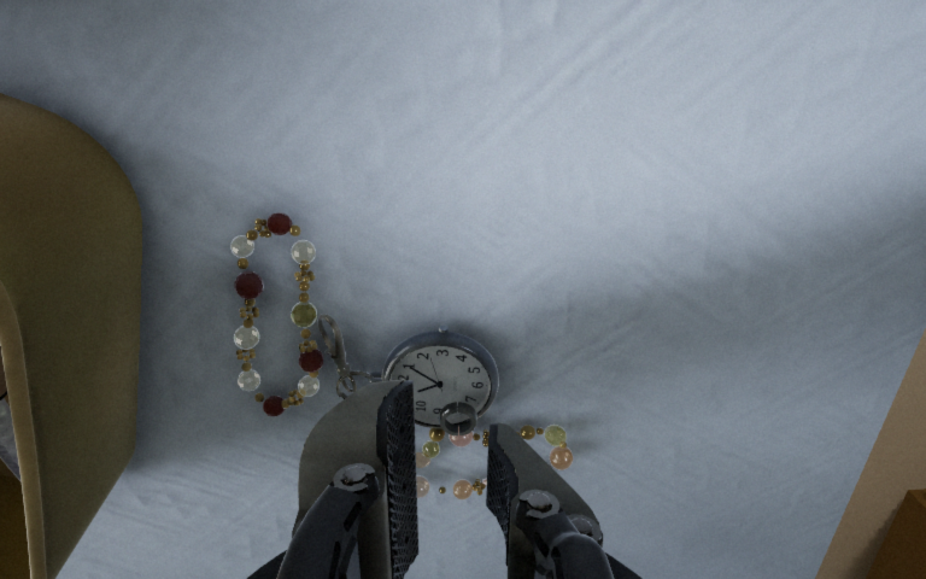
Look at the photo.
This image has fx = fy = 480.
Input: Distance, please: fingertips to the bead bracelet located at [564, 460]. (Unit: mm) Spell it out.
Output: Forty-nine millimetres.
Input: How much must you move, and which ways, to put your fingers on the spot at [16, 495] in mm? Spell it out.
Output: Left: one hundred sixty-nine millimetres; down: thirty-seven millimetres; forward: sixteen millimetres.
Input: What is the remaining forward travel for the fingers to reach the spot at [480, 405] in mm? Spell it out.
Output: Thirteen millimetres.
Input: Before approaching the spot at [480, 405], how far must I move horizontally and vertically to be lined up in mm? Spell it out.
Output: Right: ten millimetres; up: three millimetres.
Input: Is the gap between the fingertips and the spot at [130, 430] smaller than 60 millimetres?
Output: Nope.
